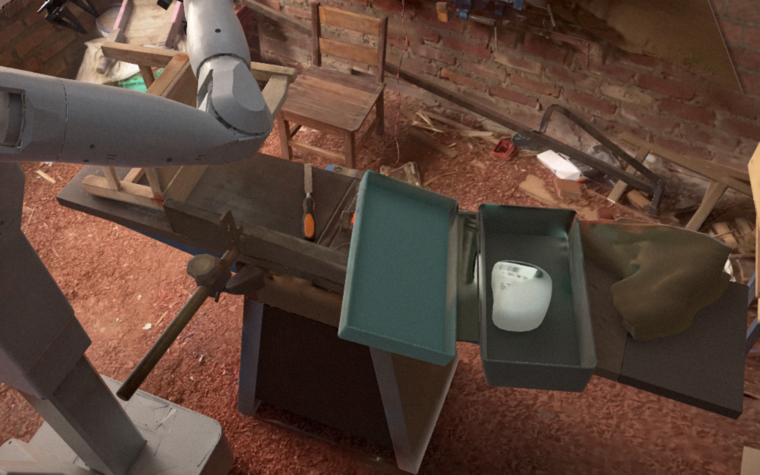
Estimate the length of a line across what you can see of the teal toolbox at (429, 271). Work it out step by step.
Real span ≈ 27.2 cm
Endpoints: (348, 259), (477, 278)
Span in the image = √((477 − 348)² + (278 − 259)²) = 130 px
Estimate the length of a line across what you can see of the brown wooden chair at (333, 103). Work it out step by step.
Real span ≈ 59.9 cm
Endpoints: (323, 157), (352, 11)
Span in the image = √((352 − 323)² + (157 − 11)²) = 149 px
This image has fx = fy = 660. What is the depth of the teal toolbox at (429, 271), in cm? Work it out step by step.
Depth = focal length × real span / span in the image = 660 × 27.2 / 130 = 138.1 cm
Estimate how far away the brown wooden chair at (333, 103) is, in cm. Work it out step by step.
Depth = focal length × real span / span in the image = 660 × 59.9 / 149 = 265.3 cm
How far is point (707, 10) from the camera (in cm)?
229.3
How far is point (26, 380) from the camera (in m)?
1.317
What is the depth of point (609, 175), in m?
2.715
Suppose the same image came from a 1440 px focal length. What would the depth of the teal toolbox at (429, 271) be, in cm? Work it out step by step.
Depth = focal length × real span / span in the image = 1440 × 27.2 / 130 = 301.3 cm
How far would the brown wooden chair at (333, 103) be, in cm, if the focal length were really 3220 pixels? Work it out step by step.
Depth = focal length × real span / span in the image = 3220 × 59.9 / 149 = 1294.5 cm
